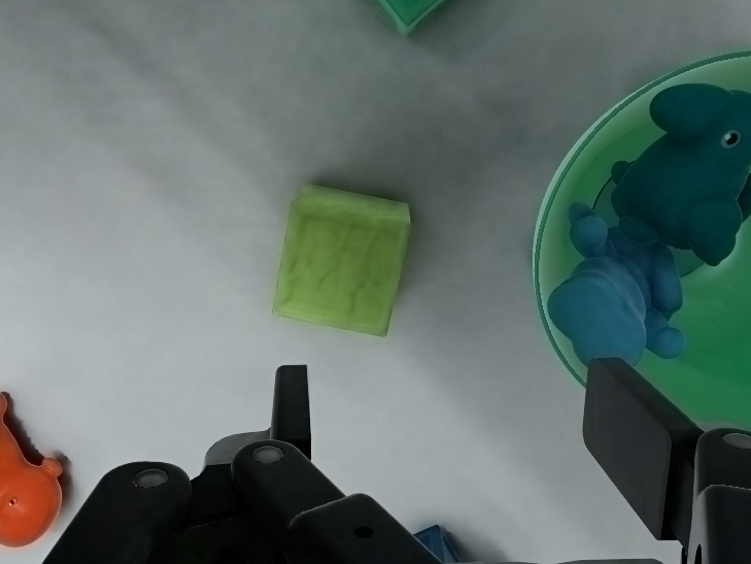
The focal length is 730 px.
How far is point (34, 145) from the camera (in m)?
0.385
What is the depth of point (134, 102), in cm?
37.3
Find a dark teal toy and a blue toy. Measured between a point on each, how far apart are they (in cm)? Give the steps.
Dark teal toy: at (715, 192), depth ≈ 30.1 cm
Blue toy: at (633, 314), depth ≈ 29.6 cm
Gap in the image plane ≈ 6.2 cm
Depth gap = 30.1 − 29.6 = 0.5 cm
Total distance = √(gap in the image plane² + depth gap²) = √(6.2² + 0.5²) = 6.2 cm
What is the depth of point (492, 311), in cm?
38.3
